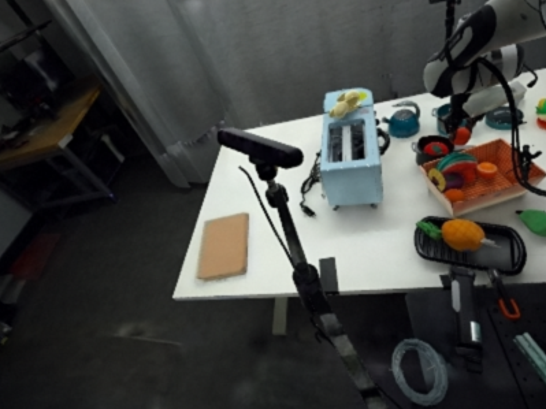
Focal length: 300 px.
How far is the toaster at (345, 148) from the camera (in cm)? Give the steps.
Physical size ≈ 20.2 cm
Edges: (321, 145), (384, 153)
Apparent size = sqrt((384 - 321)^2 + (153 - 145)^2) = 64 px
Distance = focal length * physical size / apparent size = 300 * 20.2 / 64 = 94.7 cm
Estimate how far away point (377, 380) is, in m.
1.334
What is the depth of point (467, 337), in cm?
61.7
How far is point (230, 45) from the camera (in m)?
1.728
